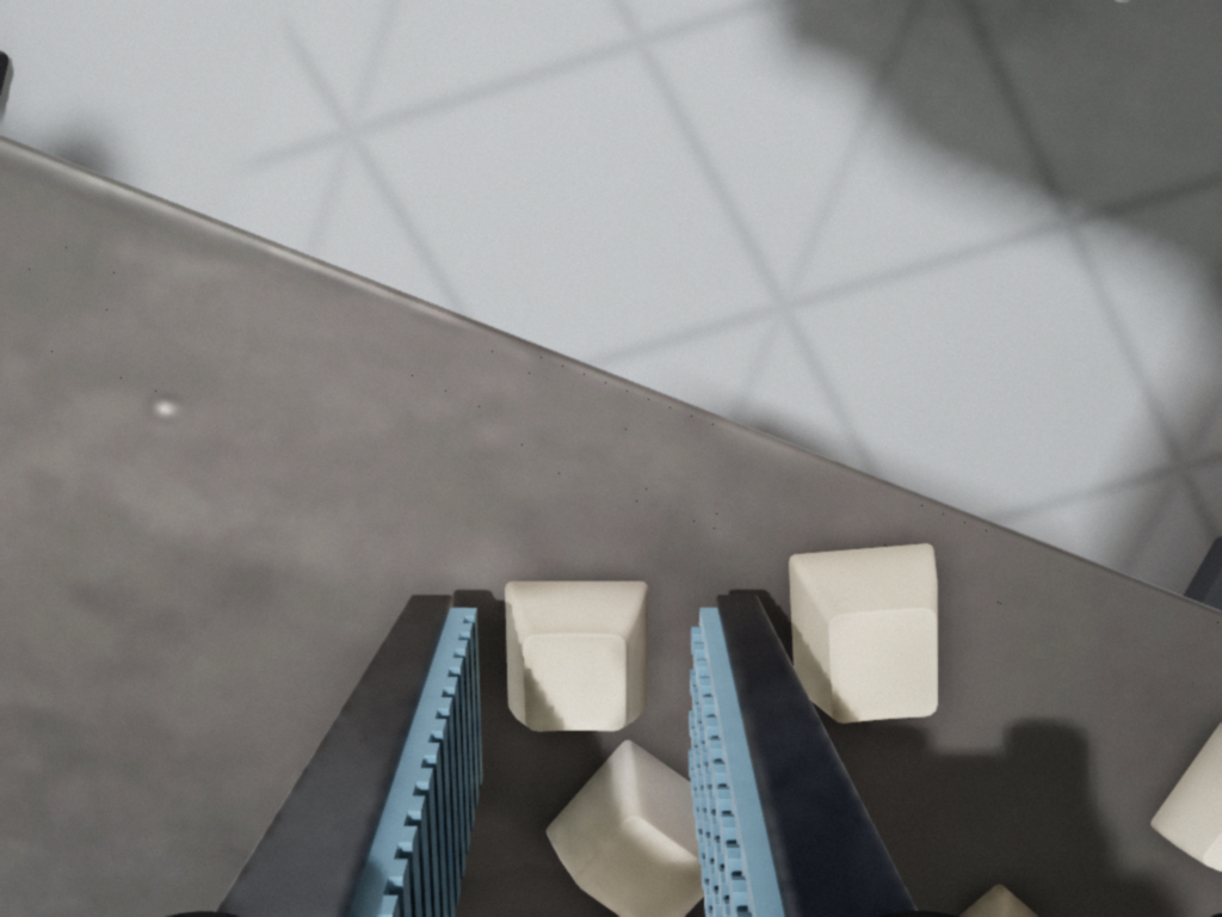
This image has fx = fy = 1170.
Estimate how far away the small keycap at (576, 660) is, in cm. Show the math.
Real size ≈ 1.8 cm
Opposite edges: (576, 581), (576, 730)
Size in the image = 730 - 581 = 149 px
Distance = focal length · real size / size in the image = 1170 · 1.8 / 149 = 14.1 cm
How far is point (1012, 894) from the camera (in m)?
0.16
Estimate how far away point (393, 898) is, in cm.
8.3
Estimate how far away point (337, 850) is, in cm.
8.7
